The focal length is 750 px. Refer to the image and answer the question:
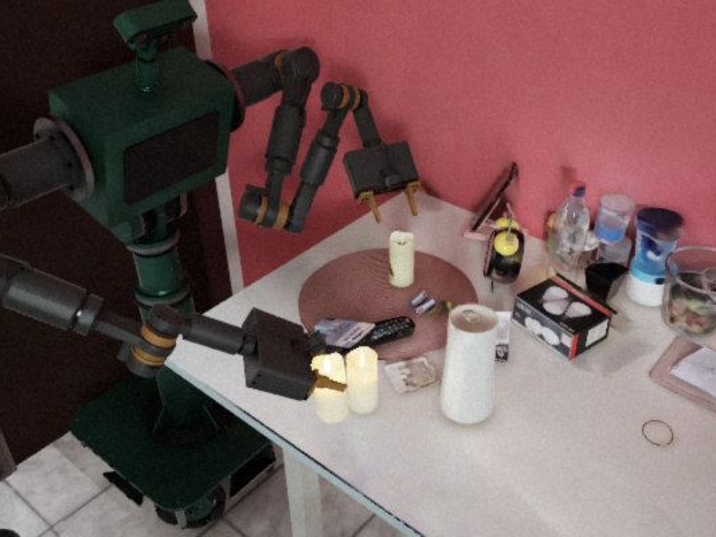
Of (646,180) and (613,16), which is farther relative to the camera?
(646,180)

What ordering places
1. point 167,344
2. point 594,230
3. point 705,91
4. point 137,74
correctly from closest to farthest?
point 167,344 < point 705,91 < point 137,74 < point 594,230

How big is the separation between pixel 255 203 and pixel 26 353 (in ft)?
3.12

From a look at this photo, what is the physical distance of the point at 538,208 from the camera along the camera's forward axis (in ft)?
5.65

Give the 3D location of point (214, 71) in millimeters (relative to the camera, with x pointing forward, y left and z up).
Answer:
(1588, 300, 412)

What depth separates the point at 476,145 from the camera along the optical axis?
1759mm

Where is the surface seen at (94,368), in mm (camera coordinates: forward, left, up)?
(2379, 821, -312)

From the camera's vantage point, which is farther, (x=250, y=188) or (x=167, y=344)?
(x=250, y=188)

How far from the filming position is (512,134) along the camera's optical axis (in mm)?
1677

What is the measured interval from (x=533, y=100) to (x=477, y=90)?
144mm

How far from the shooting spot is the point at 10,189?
53.60 inches

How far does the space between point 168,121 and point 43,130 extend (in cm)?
22.6

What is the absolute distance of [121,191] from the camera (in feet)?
4.94

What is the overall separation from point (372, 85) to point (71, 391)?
1321 mm

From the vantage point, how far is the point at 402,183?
1571 mm

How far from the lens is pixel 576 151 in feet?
5.20

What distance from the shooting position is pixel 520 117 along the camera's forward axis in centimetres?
164.2
